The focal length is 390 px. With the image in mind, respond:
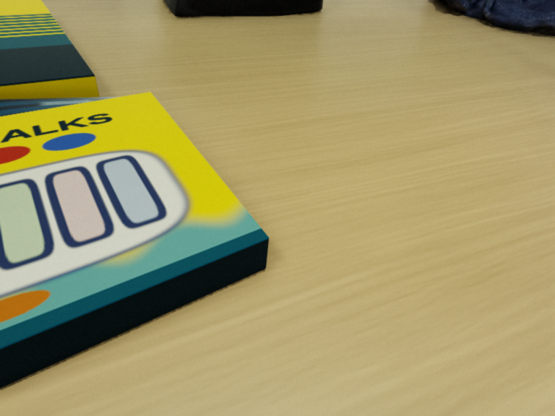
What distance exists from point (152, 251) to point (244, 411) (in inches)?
2.30

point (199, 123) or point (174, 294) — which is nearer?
point (174, 294)

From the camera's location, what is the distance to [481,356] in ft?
0.44

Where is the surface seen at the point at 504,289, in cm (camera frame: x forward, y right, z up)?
(15.9, 9.2, -3.3)

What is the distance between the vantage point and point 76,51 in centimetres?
26.1

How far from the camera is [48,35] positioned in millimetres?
280

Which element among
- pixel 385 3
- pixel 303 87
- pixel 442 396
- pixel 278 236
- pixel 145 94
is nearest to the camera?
pixel 442 396

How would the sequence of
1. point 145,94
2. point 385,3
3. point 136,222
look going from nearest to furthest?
point 136,222 < point 145,94 < point 385,3

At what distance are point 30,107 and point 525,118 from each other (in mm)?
324

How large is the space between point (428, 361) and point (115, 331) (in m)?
0.10

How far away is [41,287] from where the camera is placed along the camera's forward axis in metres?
0.12

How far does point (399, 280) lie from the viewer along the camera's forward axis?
0.16 meters

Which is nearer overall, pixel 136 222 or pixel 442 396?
pixel 442 396

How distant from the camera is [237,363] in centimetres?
12.5

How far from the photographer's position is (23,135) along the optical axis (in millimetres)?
184

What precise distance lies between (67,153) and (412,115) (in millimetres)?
218

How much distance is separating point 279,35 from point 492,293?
324mm

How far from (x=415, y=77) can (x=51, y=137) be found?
280 mm

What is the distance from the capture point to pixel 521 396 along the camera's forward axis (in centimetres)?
12.5

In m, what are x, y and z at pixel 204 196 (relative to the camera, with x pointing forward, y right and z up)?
(0.160, -0.030, 0.005)

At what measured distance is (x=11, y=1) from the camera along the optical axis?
1.099 feet

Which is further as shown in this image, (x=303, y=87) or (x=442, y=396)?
(x=303, y=87)

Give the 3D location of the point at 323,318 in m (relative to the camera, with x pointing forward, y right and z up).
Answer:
(0.141, 0.016, -0.039)
